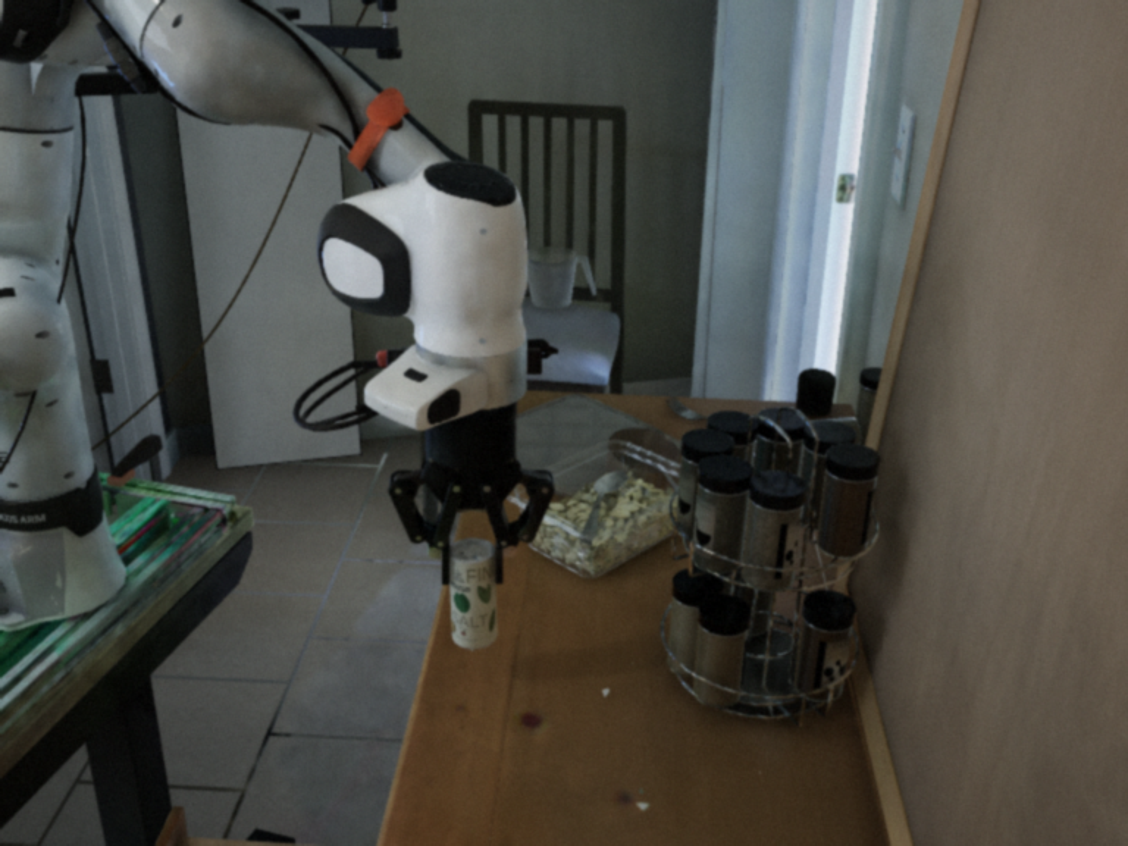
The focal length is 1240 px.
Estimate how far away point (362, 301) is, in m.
0.96
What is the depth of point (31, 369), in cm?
117.3
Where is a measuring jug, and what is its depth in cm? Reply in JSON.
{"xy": [548, 273], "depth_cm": 297.3}
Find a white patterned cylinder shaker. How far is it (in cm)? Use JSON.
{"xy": [475, 592], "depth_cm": 106.3}
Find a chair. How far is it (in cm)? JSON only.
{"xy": [585, 367], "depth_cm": 275.1}
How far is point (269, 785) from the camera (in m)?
2.24
